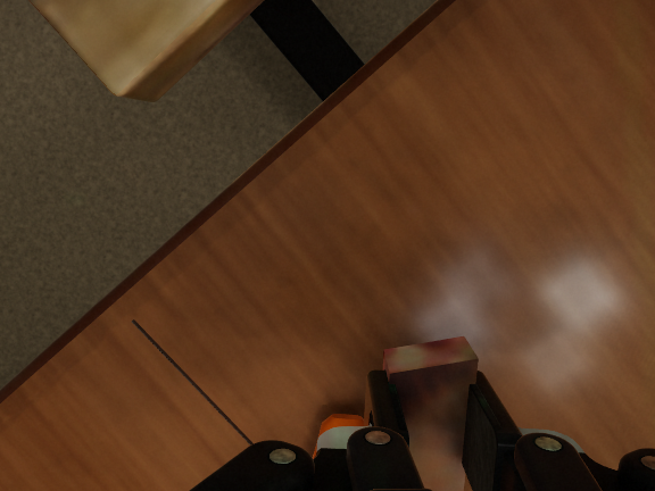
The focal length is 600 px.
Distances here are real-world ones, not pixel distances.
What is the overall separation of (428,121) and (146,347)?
112 millimetres

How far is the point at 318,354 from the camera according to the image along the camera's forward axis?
188mm

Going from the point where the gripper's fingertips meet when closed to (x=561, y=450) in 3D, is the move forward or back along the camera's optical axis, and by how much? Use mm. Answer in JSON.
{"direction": "back", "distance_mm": 48}

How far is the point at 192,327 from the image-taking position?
0.617 ft

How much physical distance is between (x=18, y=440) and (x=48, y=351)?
3.2 cm

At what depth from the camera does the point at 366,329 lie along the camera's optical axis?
0.186m

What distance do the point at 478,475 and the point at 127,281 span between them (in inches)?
4.64

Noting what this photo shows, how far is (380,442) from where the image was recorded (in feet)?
0.375

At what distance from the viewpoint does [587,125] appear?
17.2cm

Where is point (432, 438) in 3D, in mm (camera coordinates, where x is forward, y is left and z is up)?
(152, -27, -49)

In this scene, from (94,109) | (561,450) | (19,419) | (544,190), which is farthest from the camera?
(94,109)

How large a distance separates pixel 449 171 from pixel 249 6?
100 millimetres

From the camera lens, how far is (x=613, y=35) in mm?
167

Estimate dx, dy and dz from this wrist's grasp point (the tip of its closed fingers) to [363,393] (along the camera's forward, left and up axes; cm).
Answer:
(2.7, 1.4, -0.4)

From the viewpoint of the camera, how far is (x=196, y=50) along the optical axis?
21.5 cm

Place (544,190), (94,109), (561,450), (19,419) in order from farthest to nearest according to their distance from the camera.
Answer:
(94,109) > (19,419) > (544,190) > (561,450)

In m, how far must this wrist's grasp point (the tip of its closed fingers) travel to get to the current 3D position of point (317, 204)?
0.064

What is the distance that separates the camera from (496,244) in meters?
0.179

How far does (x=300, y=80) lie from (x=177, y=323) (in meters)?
0.766

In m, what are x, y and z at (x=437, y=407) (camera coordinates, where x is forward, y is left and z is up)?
(0.150, -0.028, -0.041)

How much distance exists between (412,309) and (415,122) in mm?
57

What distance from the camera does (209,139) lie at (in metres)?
0.925

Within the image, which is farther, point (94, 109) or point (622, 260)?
point (94, 109)

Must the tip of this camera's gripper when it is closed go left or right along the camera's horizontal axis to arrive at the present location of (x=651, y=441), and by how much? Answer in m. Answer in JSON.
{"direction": "right", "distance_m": 0.077}

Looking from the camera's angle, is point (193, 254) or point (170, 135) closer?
point (193, 254)

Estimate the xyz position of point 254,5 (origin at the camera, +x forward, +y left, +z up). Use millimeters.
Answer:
(220, 27, 88)

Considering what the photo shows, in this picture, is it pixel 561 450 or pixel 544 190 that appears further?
pixel 544 190
